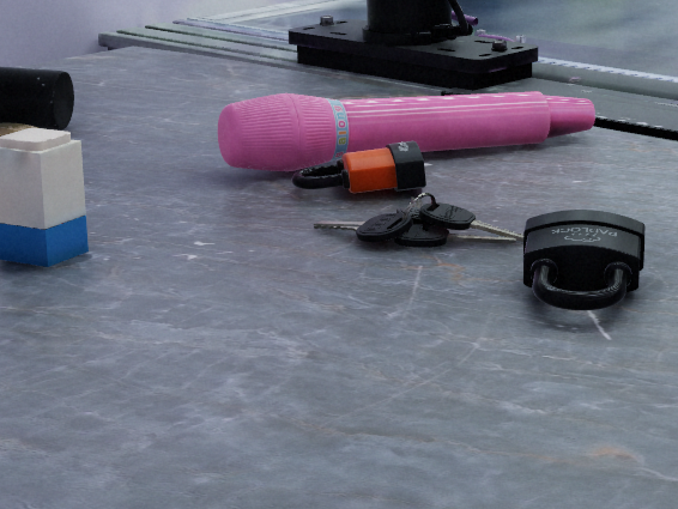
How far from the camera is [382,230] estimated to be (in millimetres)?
1007

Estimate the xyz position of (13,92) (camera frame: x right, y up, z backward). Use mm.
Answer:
(-207, 103, -1285)

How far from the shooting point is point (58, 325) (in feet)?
2.956

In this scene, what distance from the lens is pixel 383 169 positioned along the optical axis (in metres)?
1.100

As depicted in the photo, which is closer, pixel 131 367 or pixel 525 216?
pixel 131 367

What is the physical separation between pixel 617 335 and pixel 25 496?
0.923 ft

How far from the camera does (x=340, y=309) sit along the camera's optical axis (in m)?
0.911

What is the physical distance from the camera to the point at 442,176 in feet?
3.783

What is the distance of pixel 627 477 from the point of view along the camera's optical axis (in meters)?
0.707

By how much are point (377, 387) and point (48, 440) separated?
13.5 centimetres

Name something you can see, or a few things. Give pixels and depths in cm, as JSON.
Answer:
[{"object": "black padlock", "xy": [557, 254], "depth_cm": 90.9}, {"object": "pink microphone", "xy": [460, 117], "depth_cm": 119.1}]

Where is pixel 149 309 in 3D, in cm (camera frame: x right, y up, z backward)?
(-8.7, -2.5, -91.9)

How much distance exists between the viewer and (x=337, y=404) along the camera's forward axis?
0.790 metres

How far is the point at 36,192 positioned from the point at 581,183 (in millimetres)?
320

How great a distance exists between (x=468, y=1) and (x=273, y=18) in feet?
0.599

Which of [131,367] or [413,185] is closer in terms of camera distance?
[131,367]

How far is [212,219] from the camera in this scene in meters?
1.073

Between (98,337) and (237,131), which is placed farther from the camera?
(237,131)
